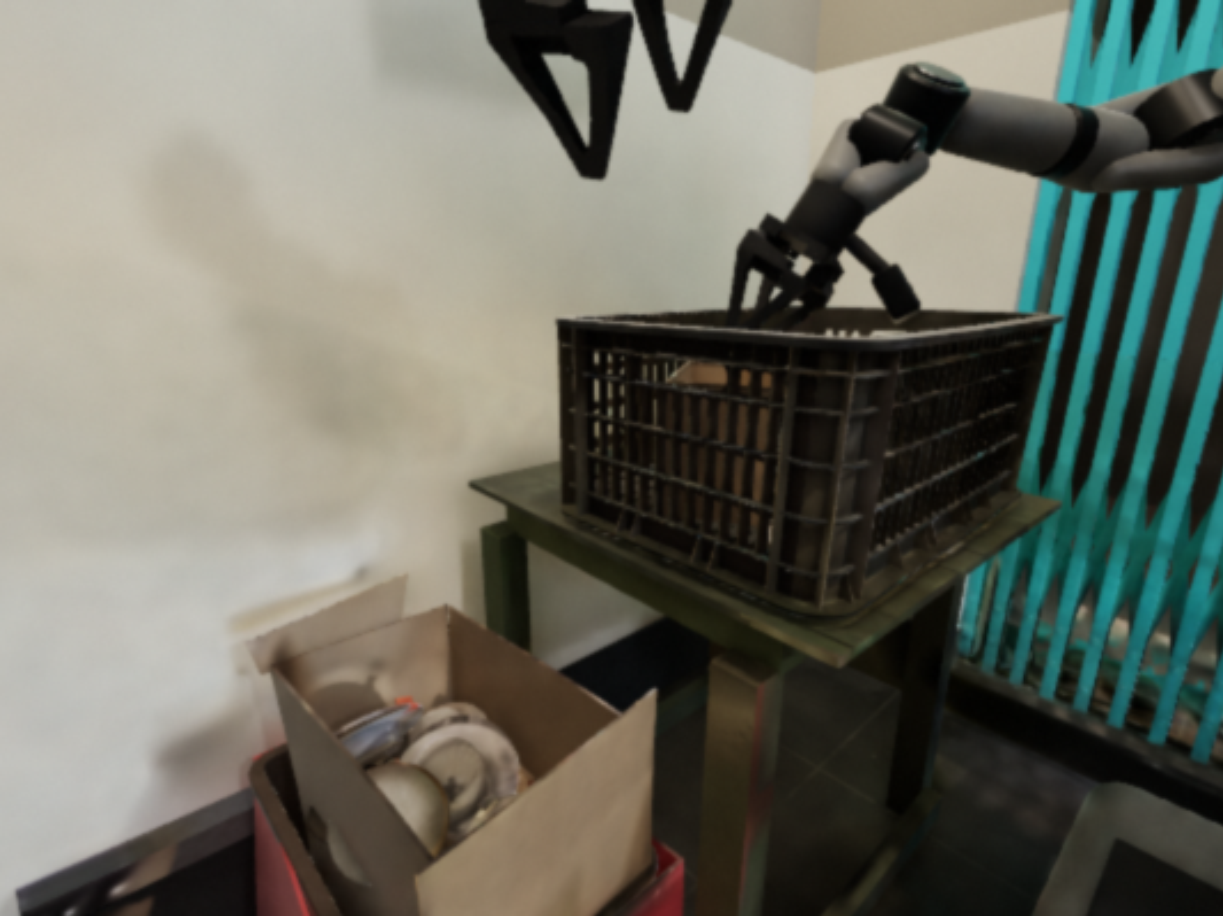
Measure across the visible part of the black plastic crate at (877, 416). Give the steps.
Real span ≈ 51.9 cm
Opposite edges: (559, 462), (1021, 462)
Apparent span = 1021 - 559 = 462 px
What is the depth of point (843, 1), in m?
1.099
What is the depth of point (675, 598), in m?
0.568
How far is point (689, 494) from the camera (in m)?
0.538
